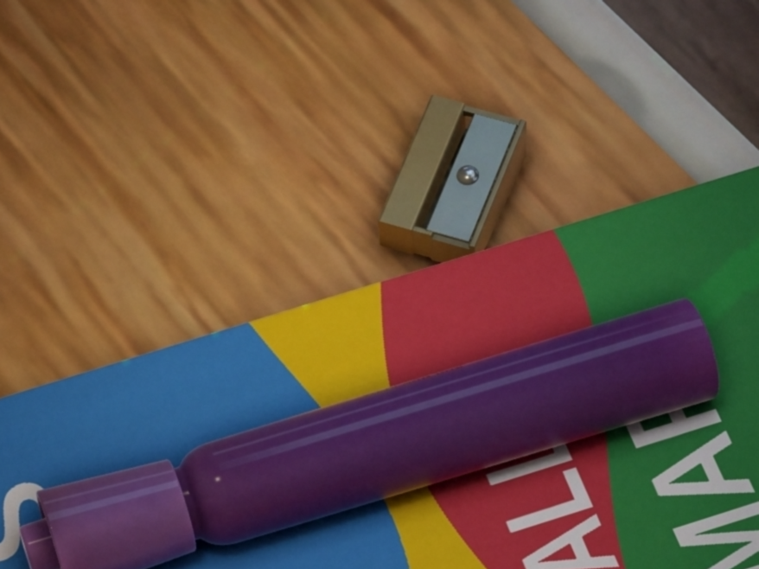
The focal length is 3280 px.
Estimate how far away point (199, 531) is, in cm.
54.9
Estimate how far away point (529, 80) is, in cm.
65.5
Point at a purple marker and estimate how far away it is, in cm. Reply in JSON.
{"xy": [360, 469], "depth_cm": 54.8}
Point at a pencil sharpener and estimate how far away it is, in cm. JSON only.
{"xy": [459, 170], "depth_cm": 63.0}
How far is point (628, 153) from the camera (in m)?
0.643
